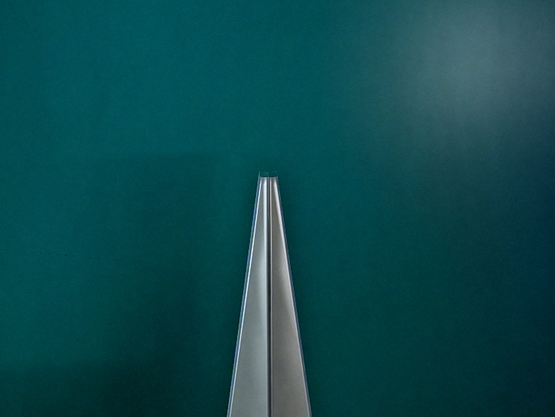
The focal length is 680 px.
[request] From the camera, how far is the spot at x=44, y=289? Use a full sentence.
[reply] In this image, the depth of the spot at x=44, y=289 is roughly 0.120 m.
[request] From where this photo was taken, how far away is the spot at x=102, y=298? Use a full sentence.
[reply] The spot at x=102, y=298 sits 0.121 m from the camera.
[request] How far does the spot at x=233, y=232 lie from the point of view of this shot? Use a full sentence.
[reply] The spot at x=233, y=232 is at a depth of 0.118 m.
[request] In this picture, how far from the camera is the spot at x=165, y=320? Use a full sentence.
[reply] The distance between the lens and the spot at x=165, y=320 is 0.122 m.
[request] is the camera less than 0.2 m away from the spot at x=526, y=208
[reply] Yes.
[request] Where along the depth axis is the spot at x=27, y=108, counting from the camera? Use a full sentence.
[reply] From where the picture was taken, the spot at x=27, y=108 is about 0.113 m away.
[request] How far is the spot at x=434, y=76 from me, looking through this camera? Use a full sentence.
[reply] Along the camera's viewing axis, the spot at x=434, y=76 is 0.113 m out.
